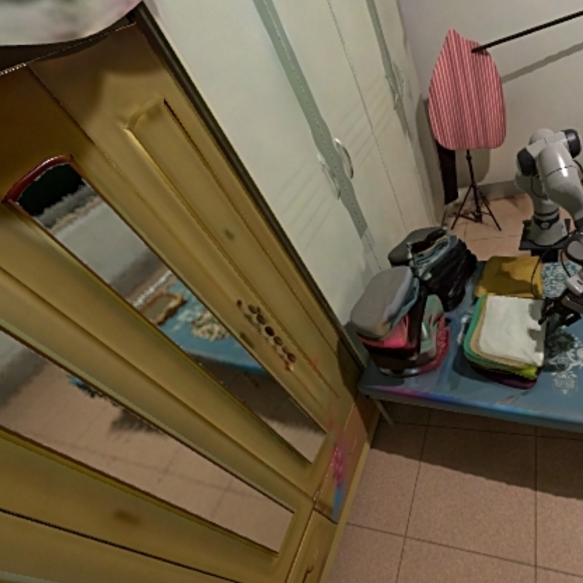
What is the distance between the white wardrobe at <346, 3> and the white folded shirt at <515, 327>, measured point to point? [m] No need to be exact. Answer in JSON.
=> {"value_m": 1.58}
Need the closer of the pink striped board at <461, 117> and the white folded shirt at <515, 327> to the camera. Answer in JSON.
=> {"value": "white folded shirt"}
Estimate the distance between the camera and the white wardrobe at <346, 3>. [m] No need to be exact. Answer in JSON.
=> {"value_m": 1.70}
Depth reading at pixel <60, 104>? [m] No need to be exact. Answer in JSON.
=> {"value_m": 0.86}
What is the depth value of pixel <349, 56>? [m] No need to be exact. Answer in JSON.
=> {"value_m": 1.69}
Find the depth of pixel <257, 112>. [m] No need to be exact. Answer in JSON.
=> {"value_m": 1.23}
Give the 3D distance separating the pink striped board at <461, 117> and pixel <349, 56>. [m] No need to be exact. Answer in JSON.
=> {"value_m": 0.91}
